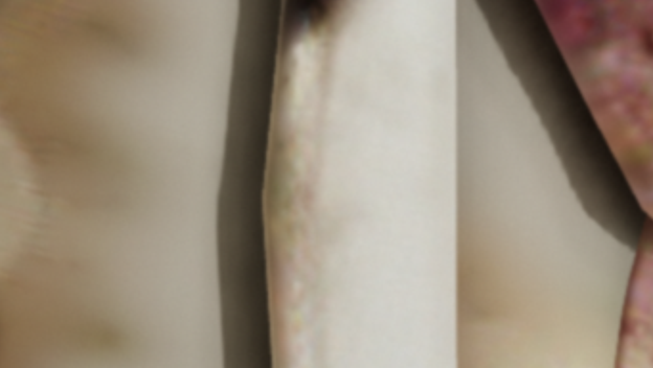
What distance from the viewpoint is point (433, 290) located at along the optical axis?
12.4 cm

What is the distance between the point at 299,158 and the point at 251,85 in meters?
0.027

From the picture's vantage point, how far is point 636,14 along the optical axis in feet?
0.410

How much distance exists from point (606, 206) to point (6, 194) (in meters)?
0.090

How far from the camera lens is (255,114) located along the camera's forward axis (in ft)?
0.479

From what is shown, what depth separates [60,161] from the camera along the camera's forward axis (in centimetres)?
14.6

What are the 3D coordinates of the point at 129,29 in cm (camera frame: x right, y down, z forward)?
(-2.9, -2.3, 14.5)

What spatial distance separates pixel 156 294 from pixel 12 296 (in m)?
0.021

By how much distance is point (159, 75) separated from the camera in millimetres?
145

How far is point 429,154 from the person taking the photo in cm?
12.3

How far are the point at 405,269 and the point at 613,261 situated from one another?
42 mm

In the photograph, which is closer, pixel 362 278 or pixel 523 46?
pixel 362 278

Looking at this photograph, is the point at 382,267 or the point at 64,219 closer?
the point at 382,267

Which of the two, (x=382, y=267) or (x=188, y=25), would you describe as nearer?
(x=382, y=267)

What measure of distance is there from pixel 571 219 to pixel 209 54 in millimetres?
59

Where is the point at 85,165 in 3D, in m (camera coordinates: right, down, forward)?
(-0.036, -0.003, 0.146)

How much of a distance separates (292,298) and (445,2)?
1.66 inches

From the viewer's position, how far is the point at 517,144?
0.482 feet

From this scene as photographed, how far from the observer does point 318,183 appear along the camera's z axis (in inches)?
4.80

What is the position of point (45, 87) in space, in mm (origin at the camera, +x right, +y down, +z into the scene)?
(-42, -14, 145)

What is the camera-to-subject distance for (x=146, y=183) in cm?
14.7
